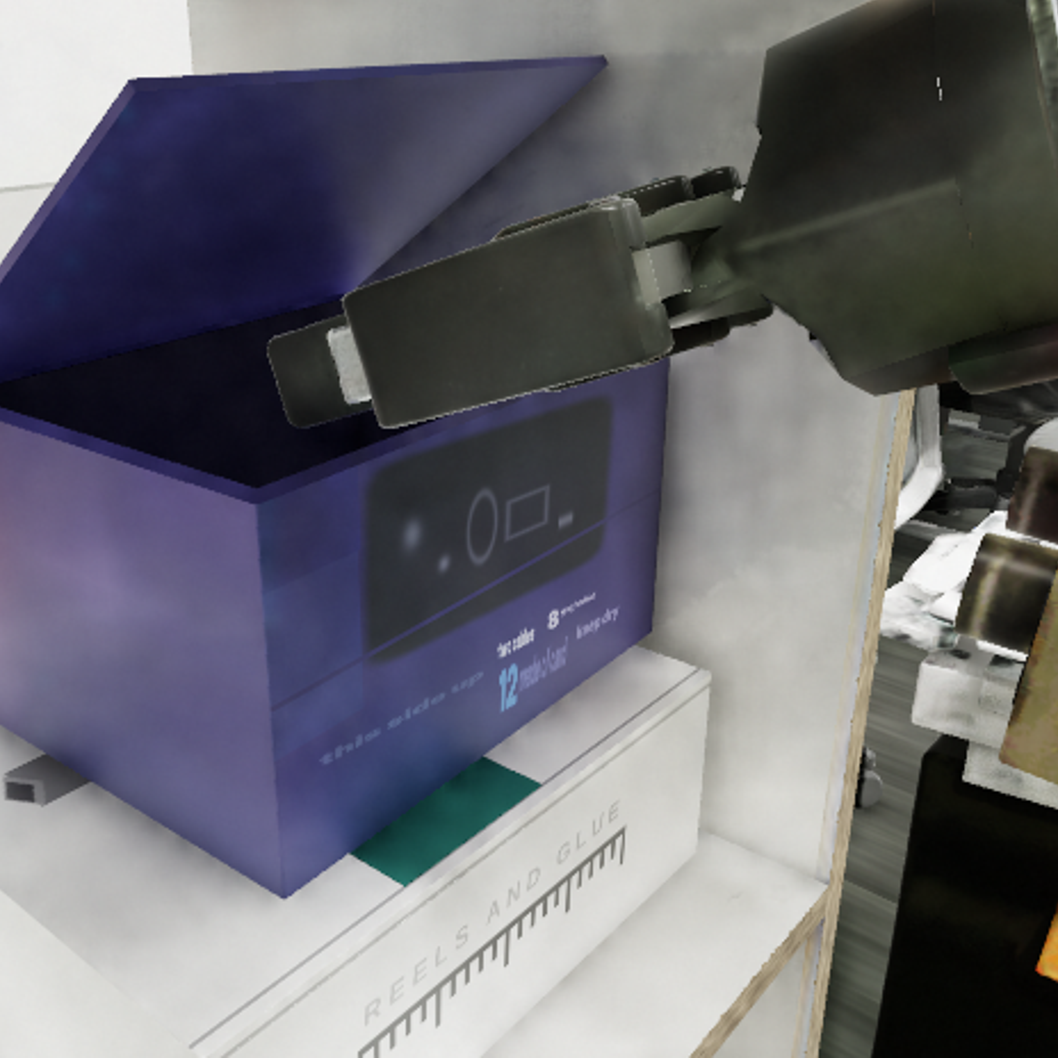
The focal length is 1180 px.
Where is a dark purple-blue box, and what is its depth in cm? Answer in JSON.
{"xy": [479, 550], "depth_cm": 31.5}
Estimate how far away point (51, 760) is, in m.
0.343
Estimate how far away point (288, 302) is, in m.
0.425
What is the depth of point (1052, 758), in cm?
18.9
